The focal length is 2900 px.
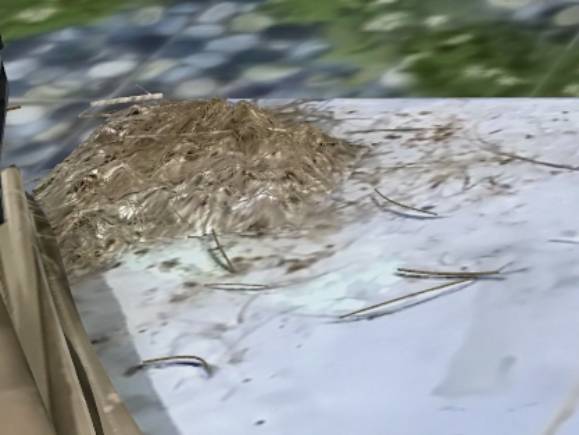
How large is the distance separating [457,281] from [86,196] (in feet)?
0.760

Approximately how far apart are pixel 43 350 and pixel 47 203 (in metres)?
0.233

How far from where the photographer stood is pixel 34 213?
143.5 centimetres

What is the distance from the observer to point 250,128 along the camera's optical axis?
1469 millimetres

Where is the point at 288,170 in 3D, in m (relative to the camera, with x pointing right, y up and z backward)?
(-0.001, 0.023, -1.442)

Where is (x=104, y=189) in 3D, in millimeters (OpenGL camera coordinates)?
(-94, 14, -1472)

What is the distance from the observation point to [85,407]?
1215 millimetres

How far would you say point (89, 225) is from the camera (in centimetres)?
143.4

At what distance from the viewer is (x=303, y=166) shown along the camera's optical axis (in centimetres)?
144.8

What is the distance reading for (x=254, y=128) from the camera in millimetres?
1469

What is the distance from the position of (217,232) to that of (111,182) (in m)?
0.081

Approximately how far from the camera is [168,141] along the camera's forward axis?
1493 mm

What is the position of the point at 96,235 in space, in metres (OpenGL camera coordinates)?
(-0.095, -0.009, -1.431)

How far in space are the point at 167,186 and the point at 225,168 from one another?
3.1 cm

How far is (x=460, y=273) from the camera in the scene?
1.333 metres

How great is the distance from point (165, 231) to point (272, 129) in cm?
8.4

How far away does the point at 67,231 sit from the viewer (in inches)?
56.61
